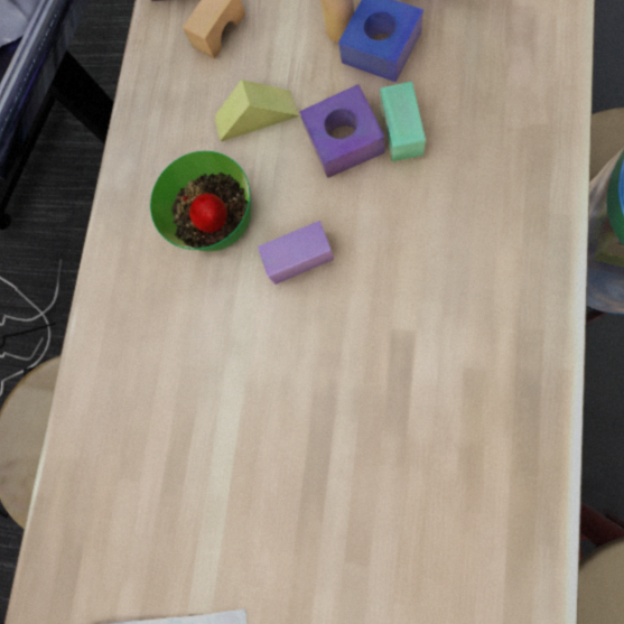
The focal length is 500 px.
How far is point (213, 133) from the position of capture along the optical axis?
2.075ft

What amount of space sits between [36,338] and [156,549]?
140.9cm

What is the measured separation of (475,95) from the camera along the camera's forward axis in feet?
1.934

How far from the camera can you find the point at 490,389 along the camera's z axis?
1.744ft

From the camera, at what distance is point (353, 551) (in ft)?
1.719

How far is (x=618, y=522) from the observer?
1321mm

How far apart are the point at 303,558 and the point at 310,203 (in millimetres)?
396

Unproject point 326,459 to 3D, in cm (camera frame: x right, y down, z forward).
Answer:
(1.6, 16.0, 54.4)

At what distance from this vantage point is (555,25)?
23.23 inches

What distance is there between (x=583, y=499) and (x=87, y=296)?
4.582 feet

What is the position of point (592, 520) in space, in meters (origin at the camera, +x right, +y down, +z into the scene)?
(0.489, 0.363, 0.882)

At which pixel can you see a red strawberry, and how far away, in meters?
(213,207), 0.556 meters

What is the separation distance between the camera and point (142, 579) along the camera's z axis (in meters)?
0.551

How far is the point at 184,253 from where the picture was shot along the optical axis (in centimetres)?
61.0

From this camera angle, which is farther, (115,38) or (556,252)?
(115,38)

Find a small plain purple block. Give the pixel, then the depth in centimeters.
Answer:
(313, 245), 54.8 centimeters

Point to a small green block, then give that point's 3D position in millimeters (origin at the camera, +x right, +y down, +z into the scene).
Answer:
[404,143], at (104, -187, 553)

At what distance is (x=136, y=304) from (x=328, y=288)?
9.34 inches

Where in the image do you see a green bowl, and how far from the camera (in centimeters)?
[160,215], 58.5 centimeters

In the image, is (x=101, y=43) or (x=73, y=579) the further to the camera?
(x=101, y=43)

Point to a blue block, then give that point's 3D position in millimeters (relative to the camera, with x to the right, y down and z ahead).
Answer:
(392, 21), at (97, -348, 591)

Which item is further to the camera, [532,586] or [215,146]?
[215,146]
